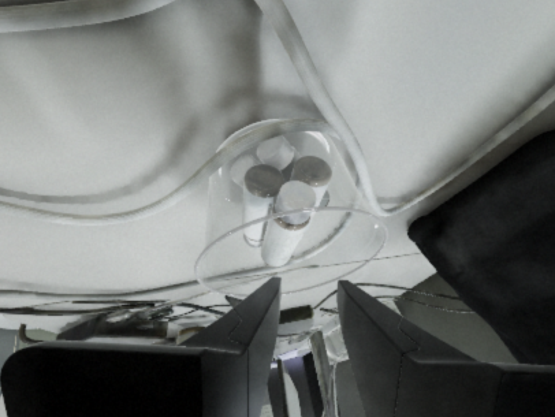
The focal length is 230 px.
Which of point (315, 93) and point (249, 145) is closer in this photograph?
point (315, 93)

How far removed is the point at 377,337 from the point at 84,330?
457 millimetres

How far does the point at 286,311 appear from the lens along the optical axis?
553mm

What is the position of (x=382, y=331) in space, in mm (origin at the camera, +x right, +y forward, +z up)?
(28, 61, -32)

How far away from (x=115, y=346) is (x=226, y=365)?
0.058 feet

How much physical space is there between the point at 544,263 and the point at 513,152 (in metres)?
0.105

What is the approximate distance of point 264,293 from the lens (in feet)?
0.277

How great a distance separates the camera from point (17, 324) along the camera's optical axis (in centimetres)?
110.4

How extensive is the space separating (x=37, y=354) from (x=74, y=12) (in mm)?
117

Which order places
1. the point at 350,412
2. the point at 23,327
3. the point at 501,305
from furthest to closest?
the point at 350,412, the point at 23,327, the point at 501,305

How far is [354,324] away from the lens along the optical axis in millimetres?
79

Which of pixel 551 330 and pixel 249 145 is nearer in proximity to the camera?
pixel 249 145

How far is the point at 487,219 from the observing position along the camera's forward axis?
0.230m

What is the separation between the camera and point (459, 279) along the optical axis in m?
0.242

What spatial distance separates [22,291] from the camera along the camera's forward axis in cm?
26.4

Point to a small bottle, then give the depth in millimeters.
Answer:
(280,250), 157 millimeters

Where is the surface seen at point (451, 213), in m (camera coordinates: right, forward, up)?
(0.204, 0.261, -0.005)

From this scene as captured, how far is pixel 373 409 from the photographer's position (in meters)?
0.065
